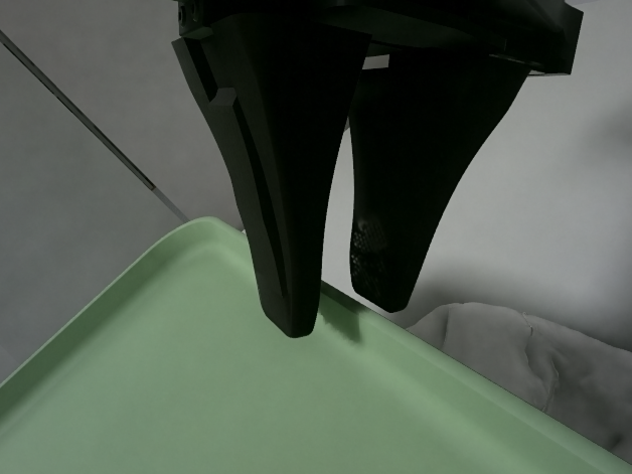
(1) Is the spot at x=430, y=154 nearer to the point the photo was taken from than the spot at x=606, y=310?
Solution: Yes
(2) Of the spot at x=613, y=139 and the spot at x=383, y=428, which one is farther from the camera?
Solution: The spot at x=613, y=139
(3) Checking: how far is the spot at x=373, y=172 from my camera right now? Give it in mm.
Solution: Approximately 129 millimeters
(4) Measure the straight-line distance from the spot at x=606, y=310 to the spot at x=481, y=169. Give it in mm.
Solution: Approximately 161 millimeters
(5) What is the distance between the camera and the spot at x=481, y=169? Give it in mm.
Solution: Approximately 342 millimeters
(6) Distance of the spot at x=613, y=139 relative to the spot at x=430, y=154? Give it in mm.
Solution: Approximately 254 millimeters
(7) At what distance from the camera does the spot at x=102, y=261 appear? Give it in mm.
Solution: Approximately 439 millimeters
(8) Checking: how far is the spot at x=383, y=428 from the spot at x=373, y=172? Give it in mm.
Solution: Approximately 71 millimeters
